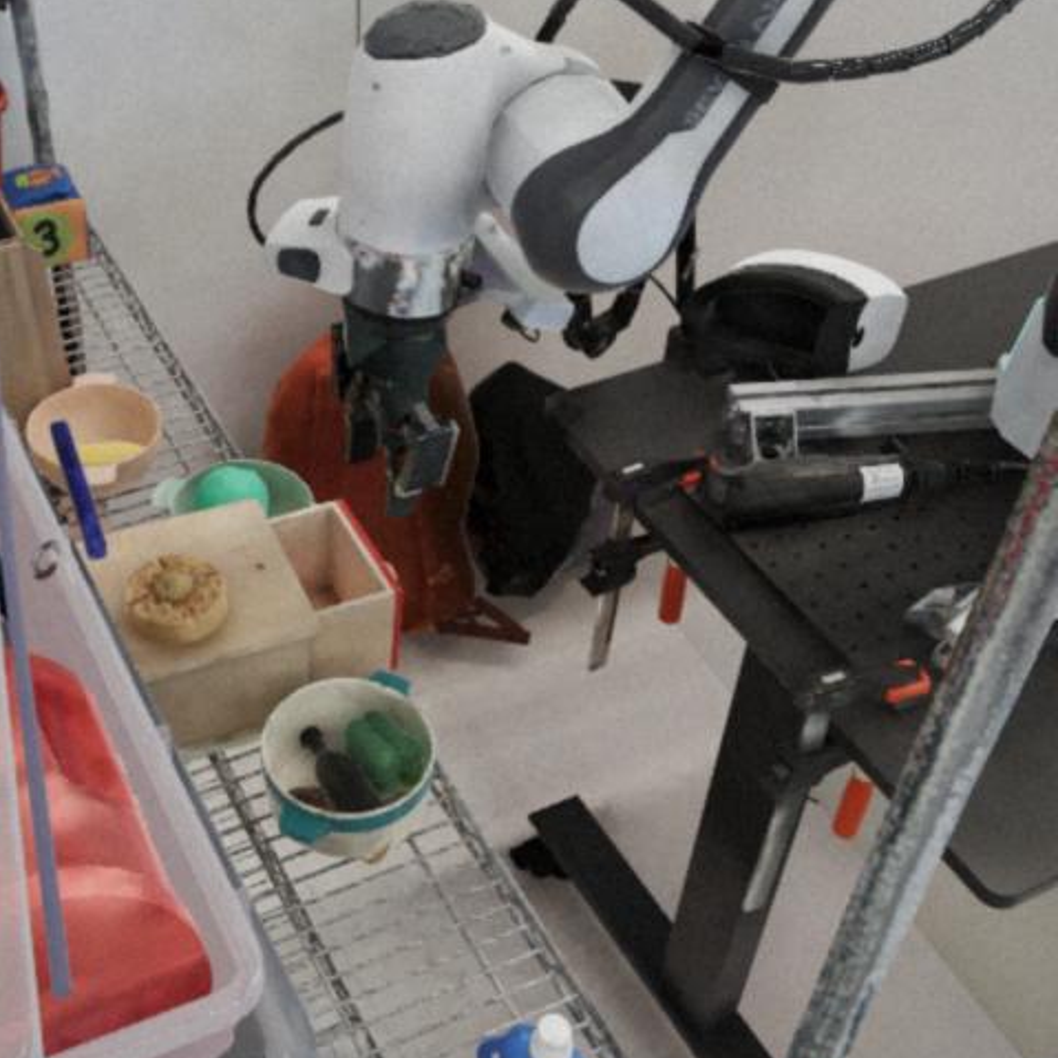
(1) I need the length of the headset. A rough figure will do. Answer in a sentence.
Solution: The longest side of the headset is approximately 18 centimetres.
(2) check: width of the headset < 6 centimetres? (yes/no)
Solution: no
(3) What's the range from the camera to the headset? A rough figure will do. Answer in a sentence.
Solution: The headset is at a depth of 134 centimetres.
